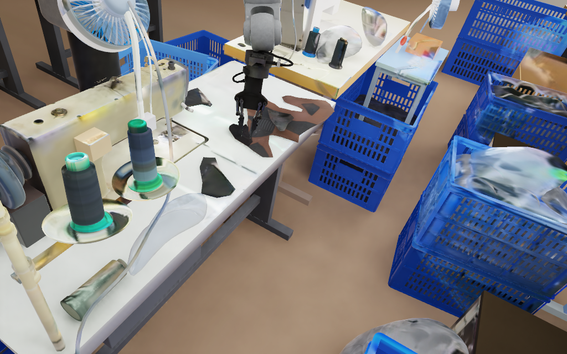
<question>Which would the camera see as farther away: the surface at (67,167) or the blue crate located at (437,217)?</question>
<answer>the blue crate located at (437,217)</answer>
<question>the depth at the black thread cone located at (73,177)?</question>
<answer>49.9 cm</answer>
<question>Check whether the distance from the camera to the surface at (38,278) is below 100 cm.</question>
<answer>yes</answer>
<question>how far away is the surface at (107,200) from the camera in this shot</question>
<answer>61.8 cm</answer>
